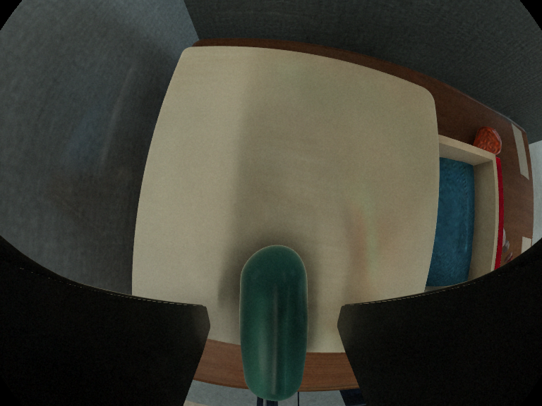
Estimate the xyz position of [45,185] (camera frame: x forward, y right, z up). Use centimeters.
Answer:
(10.2, -16.6, 1.3)

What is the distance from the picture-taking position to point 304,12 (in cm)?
16.8

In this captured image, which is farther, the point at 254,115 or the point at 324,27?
the point at 324,27

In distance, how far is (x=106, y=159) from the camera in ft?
0.53

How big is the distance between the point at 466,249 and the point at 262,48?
0.661 ft

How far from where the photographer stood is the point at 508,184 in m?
0.19

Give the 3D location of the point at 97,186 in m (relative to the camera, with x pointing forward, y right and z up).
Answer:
(0.154, -0.154, 0.015)

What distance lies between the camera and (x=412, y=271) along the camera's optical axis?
0.291 ft

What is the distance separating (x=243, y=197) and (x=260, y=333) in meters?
0.05

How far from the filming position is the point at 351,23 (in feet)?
0.56

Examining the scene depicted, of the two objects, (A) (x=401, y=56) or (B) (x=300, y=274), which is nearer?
(B) (x=300, y=274)

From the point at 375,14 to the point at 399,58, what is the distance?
3.14 inches

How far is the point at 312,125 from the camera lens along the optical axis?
93mm

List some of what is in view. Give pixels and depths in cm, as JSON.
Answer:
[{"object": "green capsule-shaped toy", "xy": [275, 342], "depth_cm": 6.2}, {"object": "drawer", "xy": [488, 245], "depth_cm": 11.0}]

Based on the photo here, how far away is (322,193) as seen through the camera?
0.09m

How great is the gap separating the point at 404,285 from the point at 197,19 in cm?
30.5

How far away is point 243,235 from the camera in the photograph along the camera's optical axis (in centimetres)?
9.0

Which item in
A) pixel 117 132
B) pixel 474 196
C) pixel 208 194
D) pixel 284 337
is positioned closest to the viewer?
pixel 284 337
